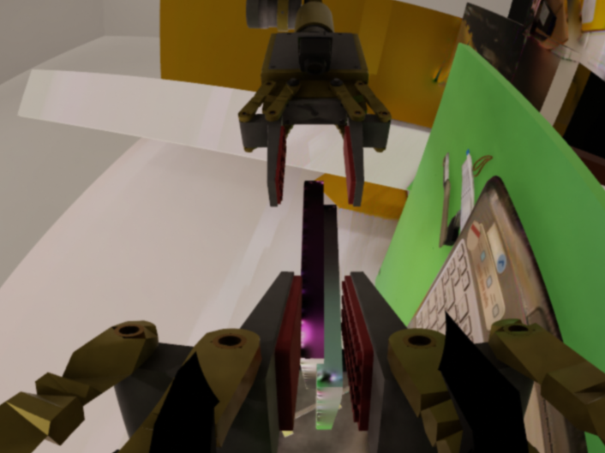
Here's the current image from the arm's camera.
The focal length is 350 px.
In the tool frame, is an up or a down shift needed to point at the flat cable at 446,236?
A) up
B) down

B) down

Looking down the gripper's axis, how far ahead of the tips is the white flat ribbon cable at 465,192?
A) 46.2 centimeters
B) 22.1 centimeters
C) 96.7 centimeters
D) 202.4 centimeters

B) 22.1 centimeters

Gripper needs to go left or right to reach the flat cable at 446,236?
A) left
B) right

B) right

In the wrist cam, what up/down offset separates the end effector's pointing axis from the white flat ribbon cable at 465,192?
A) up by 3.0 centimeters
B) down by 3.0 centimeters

A) up by 3.0 centimeters

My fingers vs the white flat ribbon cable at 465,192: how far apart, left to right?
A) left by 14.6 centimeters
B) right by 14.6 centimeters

B) right by 14.6 centimeters

